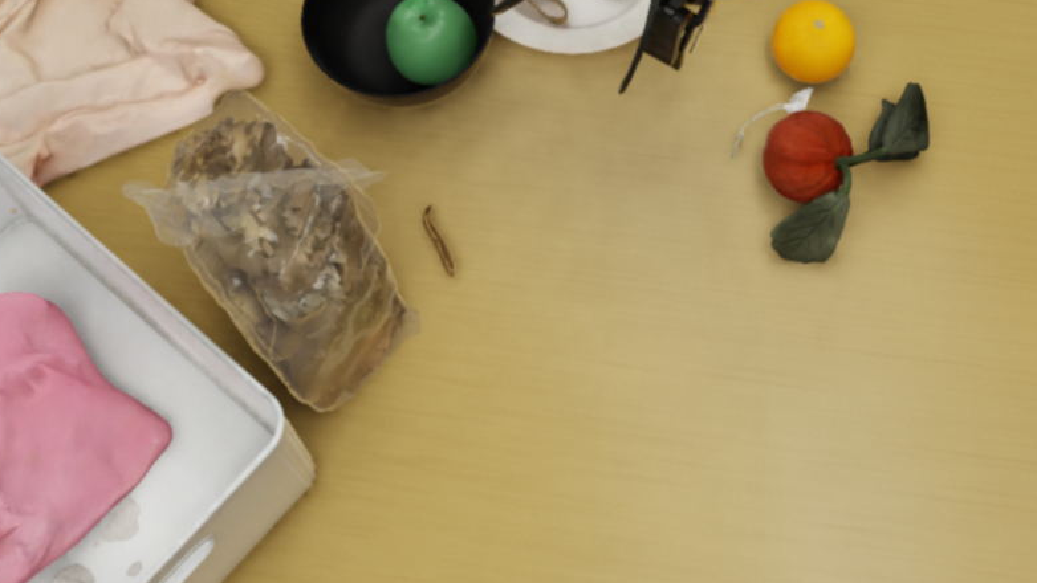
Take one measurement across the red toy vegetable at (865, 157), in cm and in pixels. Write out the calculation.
True size ≈ 14.9 cm
Endpoints: (774, 189), (929, 135)
Size in the image = √((929 - 774)² + (189 - 135)²) = 164 px
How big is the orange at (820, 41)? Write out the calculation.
True size ≈ 7.6 cm
Endpoints: (772, 41), (856, 41)
Size in the image = 856 - 772 = 84 px
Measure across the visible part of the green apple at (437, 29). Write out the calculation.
True size ≈ 8.0 cm
Endpoints: (397, 70), (461, 6)
Size in the image = √((461 - 397)² + (70 - 6)²) = 91 px
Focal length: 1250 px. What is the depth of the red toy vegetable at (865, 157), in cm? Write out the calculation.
Distance from the camera = focal length · true size / size in the image = 1250 · 14.9 / 164 = 113.6 cm
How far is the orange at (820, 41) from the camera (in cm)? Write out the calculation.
Distance from the camera = focal length · true size / size in the image = 1250 · 7.6 / 84 = 113.1 cm
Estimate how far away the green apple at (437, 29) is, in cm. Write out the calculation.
Distance from the camera = focal length · true size / size in the image = 1250 · 8.0 / 91 = 109.9 cm
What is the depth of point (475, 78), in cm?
115.7
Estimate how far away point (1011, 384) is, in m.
1.047
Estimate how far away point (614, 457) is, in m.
1.009
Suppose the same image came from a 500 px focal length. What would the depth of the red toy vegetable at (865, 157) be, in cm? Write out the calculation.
Distance from the camera = focal length · true size / size in the image = 500 · 14.9 / 164 = 45.4 cm
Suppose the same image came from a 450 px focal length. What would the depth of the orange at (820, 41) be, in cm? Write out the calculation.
Distance from the camera = focal length · true size / size in the image = 450 · 7.6 / 84 = 40.7 cm
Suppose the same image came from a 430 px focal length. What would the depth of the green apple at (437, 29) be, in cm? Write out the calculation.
Distance from the camera = focal length · true size / size in the image = 430 · 8.0 / 91 = 37.8 cm
